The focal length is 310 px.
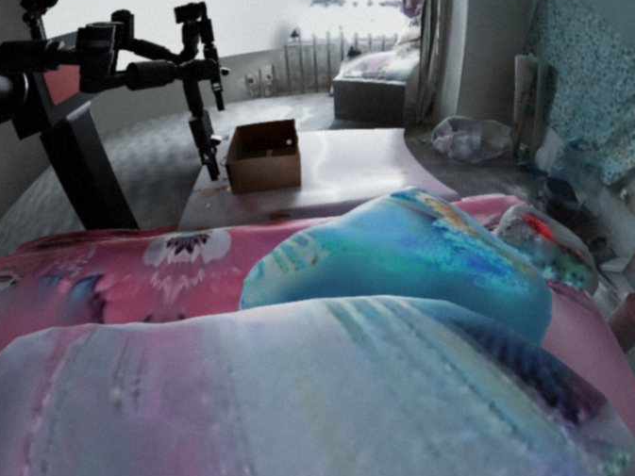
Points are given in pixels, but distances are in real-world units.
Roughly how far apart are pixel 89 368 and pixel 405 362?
309mm

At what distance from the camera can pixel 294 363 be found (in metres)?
0.255

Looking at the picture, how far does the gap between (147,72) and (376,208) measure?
0.597 metres

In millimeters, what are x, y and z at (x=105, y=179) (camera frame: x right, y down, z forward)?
(-770, -215, 950)

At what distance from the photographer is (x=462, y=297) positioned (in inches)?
14.17

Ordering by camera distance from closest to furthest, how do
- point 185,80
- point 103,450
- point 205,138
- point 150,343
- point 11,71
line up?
1. point 103,450
2. point 150,343
3. point 11,71
4. point 185,80
5. point 205,138

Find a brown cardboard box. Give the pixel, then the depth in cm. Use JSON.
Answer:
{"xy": [250, 177], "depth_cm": 92.4}

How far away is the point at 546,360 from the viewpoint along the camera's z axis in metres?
0.239

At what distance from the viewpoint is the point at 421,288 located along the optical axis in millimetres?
388

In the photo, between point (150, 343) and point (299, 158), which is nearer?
point (150, 343)

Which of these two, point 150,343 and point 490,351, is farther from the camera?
point 150,343

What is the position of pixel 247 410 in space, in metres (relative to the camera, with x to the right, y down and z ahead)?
(-0.055, 0.139, 0.222)

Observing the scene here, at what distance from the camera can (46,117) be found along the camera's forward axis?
2.041 ft

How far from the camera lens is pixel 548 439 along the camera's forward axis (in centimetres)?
16.4

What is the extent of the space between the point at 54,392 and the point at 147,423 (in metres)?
0.125

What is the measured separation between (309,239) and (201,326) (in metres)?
0.240

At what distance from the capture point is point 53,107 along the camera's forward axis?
0.641 meters

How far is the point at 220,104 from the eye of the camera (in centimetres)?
99.9
